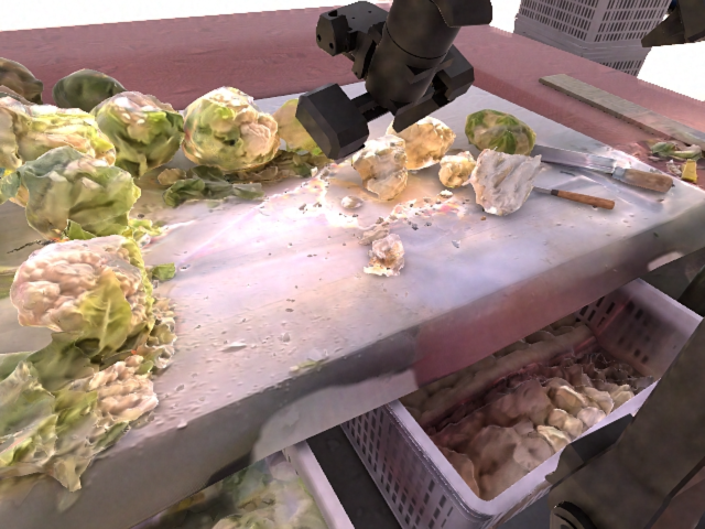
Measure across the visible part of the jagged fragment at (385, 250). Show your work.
True size ≈ 5.4 cm
Endpoints: (383, 274), (387, 236)
Size in pixels = √((387 − 383)² + (274 − 236)²) = 38 px
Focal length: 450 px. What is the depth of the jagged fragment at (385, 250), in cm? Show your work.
Distance = focal length × true size / size in pixels = 450 × 5.4 / 38 = 63.9 cm
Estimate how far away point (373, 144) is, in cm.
80.0
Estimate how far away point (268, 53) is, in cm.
144.2
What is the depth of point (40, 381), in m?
0.458
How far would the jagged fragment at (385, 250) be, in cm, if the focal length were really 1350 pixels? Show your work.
Distance = focal length × true size / size in pixels = 1350 × 5.4 / 38 = 191.8 cm
